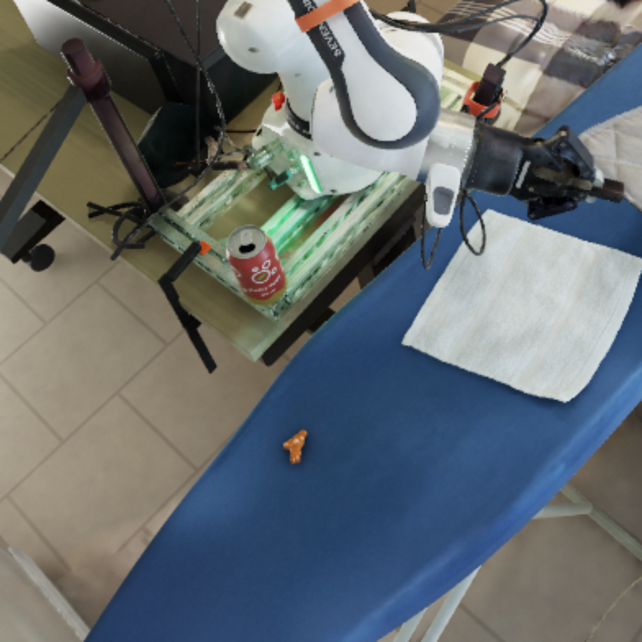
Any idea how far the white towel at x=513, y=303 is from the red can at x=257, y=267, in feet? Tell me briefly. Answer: Looks like 1 foot.
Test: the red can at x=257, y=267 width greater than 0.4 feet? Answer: No.
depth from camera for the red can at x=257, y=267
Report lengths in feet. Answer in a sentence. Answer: I'd say 4 feet.
